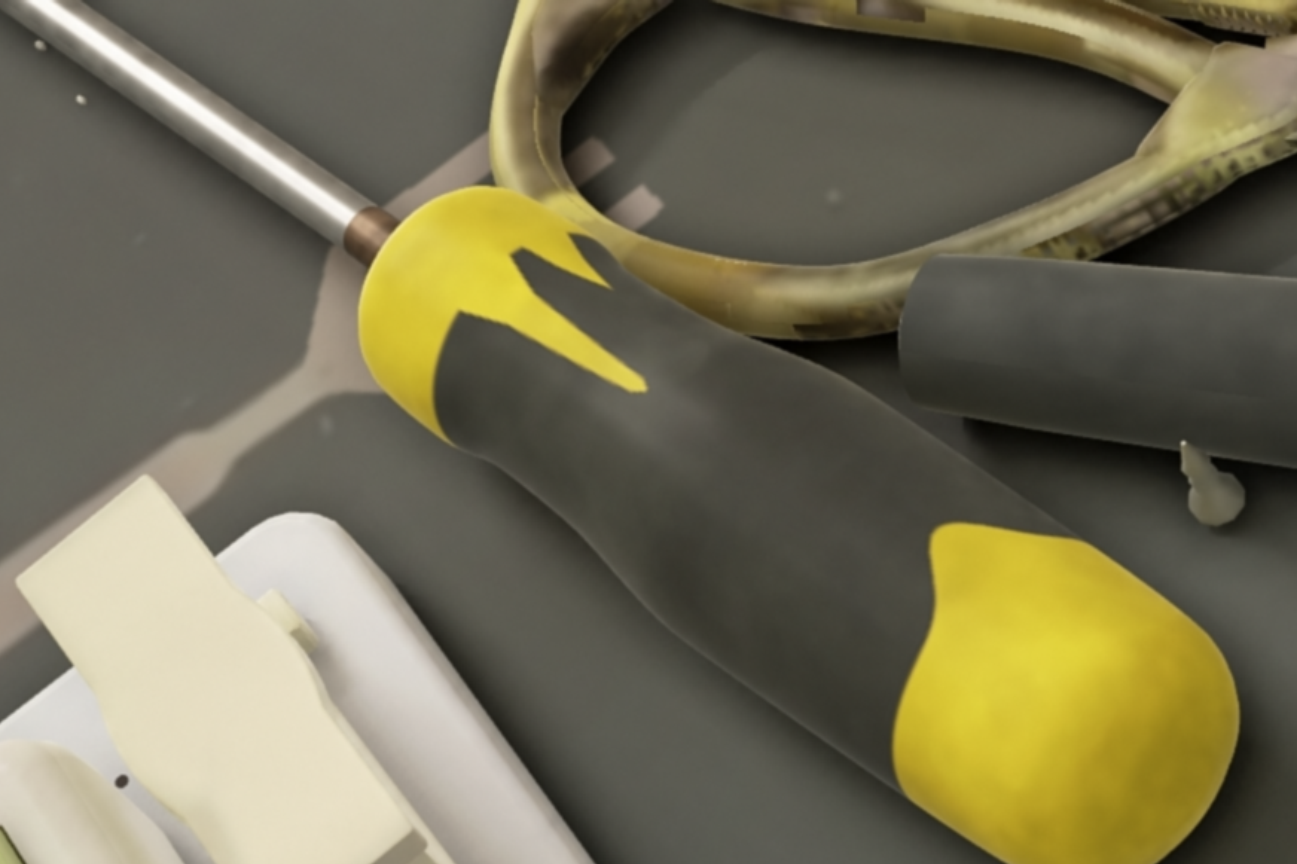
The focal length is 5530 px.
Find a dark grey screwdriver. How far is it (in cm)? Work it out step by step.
Pixel: (1150, 390)
Opposite edges: (1113, 441), (1128, 264)
Apparent size = √((1128 − 1113)² + (441 − 264)²) = 178 px
Physical size ≈ 2.1 cm
Distance from the camera = focal length × physical size ÷ apparent size = 5530 × 2.1 ÷ 178 = 65.2 cm
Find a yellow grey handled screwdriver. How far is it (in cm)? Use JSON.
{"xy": [879, 623], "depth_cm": 62.7}
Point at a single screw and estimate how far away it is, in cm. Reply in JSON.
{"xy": [1226, 497], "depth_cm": 65.2}
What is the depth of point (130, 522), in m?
0.651
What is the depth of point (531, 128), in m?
0.714
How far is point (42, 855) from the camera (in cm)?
63.9
